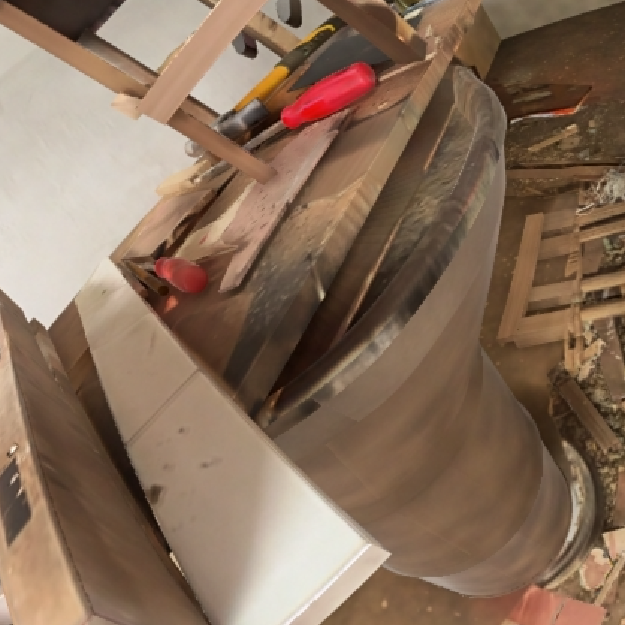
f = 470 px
depth from camera for the long whitish board at (199, 464) 177 millimeters
what is distance of the red screwdriver at (328, 100) to the camera 372 millimeters
How far does the surface at (124, 362) lie from the point of view of this shot? 274 millimeters
Say which is nearer to the lens: the surface at (422, 100) or the mortised wooden post at (144, 624). the mortised wooden post at (144, 624)
i need the depth for the surface at (231, 229) 341 millimeters
Depth estimate for the surface at (229, 313), please. 270 millimeters
